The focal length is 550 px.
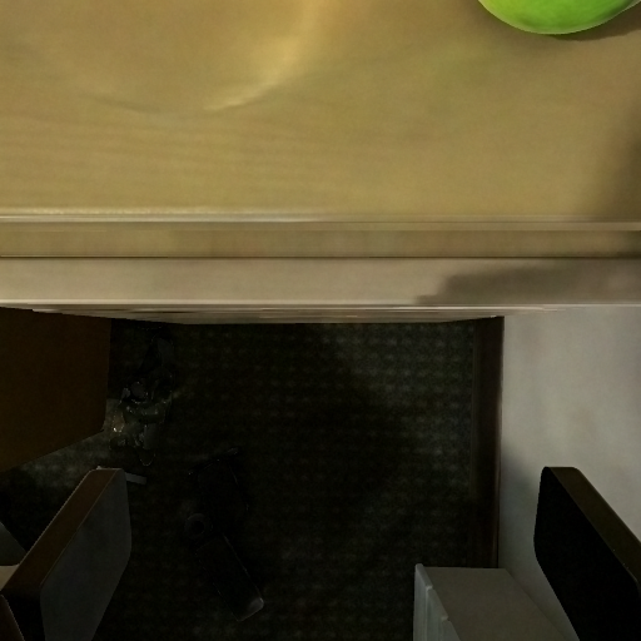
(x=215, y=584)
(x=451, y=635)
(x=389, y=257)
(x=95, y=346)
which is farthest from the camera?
(x=215, y=584)

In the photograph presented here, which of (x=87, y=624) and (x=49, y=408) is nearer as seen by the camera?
(x=87, y=624)

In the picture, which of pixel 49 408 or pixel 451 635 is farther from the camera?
pixel 49 408

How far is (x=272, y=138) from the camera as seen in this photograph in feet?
0.61

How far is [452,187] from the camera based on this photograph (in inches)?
7.28

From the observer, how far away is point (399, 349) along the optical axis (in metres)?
0.92

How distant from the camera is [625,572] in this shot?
8.3 centimetres

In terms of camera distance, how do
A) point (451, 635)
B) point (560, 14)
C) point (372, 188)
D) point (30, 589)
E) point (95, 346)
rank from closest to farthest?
point (30, 589), point (560, 14), point (372, 188), point (451, 635), point (95, 346)

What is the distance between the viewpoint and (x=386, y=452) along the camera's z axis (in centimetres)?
91.4

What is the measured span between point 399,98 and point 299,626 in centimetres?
92.3

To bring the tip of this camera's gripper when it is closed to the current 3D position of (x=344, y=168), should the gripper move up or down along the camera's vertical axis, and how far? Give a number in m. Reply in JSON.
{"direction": "up", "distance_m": 0.088}

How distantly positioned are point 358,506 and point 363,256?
761 mm

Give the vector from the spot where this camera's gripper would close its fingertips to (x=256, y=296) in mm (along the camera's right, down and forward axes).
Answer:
(-29, -47, 91)

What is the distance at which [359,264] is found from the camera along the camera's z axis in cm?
22.4

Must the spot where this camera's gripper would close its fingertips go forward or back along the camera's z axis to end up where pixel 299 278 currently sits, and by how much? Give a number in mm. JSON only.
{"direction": "forward", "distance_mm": 91}

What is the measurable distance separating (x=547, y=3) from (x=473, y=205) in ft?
0.20

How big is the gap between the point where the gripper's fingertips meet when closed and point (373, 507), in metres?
0.83

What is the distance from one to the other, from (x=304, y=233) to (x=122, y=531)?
143 mm

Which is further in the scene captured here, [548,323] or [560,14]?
[548,323]

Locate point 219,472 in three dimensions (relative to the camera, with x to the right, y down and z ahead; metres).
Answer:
(-0.162, 0.245, 0.892)

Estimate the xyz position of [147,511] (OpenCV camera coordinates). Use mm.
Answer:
(-284, 312, 907)

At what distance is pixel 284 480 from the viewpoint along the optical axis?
911mm

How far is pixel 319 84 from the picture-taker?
0.19 metres

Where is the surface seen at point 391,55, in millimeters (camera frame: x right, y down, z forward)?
(24, -89, 186)

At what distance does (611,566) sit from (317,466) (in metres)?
0.85

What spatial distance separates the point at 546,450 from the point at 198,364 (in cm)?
54.2

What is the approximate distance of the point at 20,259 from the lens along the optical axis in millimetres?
223
